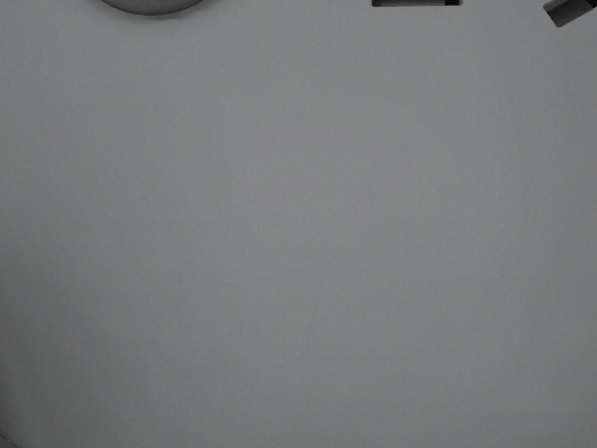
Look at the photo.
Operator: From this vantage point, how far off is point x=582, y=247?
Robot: 6 cm.
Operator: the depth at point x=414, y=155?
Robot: 6 cm.
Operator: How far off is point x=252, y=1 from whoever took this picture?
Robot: 7 cm.
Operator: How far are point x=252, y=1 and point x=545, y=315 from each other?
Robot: 4 cm.
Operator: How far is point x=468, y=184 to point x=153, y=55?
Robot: 3 cm.
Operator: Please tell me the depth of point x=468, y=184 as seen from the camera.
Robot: 6 cm.
